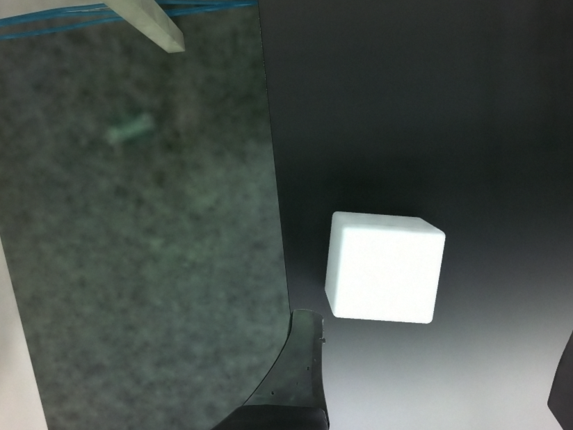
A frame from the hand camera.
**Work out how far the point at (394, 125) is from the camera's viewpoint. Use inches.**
~6.8 inches

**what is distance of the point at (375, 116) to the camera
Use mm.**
~172 millimetres

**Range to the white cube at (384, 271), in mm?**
~154 millimetres

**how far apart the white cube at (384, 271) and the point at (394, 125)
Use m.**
~0.055 metres

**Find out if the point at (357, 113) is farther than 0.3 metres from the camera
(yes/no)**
no

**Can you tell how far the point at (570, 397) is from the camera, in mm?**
~116 millimetres

